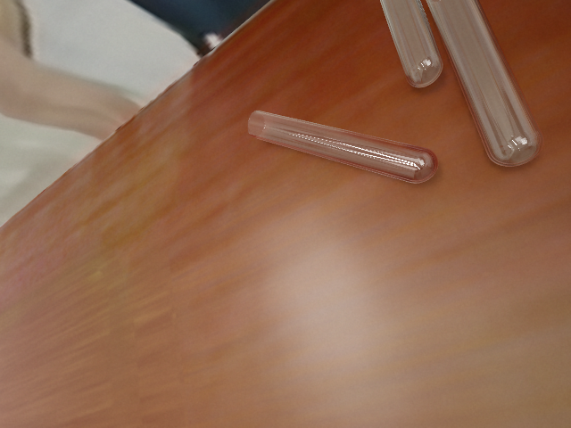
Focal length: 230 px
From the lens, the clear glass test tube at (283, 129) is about 91 millimetres away.
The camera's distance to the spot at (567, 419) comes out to 52 millimetres.
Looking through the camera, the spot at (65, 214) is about 174 millimetres away.
